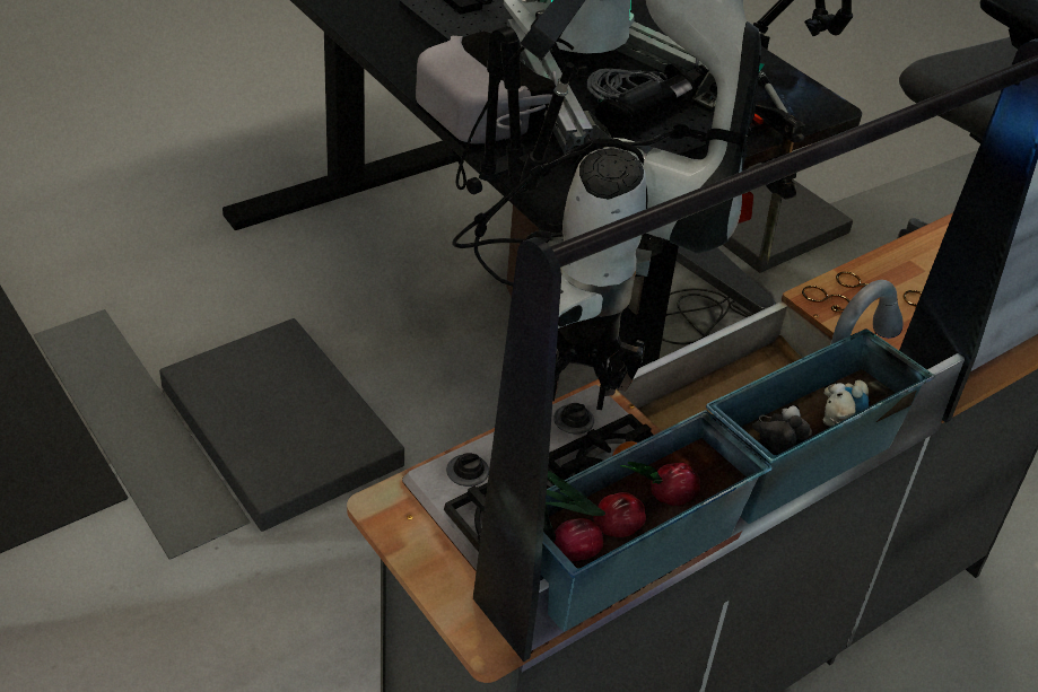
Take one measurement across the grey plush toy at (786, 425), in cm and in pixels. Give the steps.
Physical span ≈ 5.2 cm
Opposite edges: (762, 439), (801, 417)
Apparent span = √((801 - 762)² + (439 - 417)²) = 45 px
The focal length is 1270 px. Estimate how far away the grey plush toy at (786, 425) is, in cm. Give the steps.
Distance = focal length × physical span / apparent span = 1270 × 5.2 / 45 = 146.8 cm
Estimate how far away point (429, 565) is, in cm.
142.2
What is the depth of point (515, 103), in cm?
167.0
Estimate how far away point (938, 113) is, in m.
1.273
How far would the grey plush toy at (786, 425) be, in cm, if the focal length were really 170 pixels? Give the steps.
Distance = focal length × physical span / apparent span = 170 × 5.2 / 45 = 19.6 cm
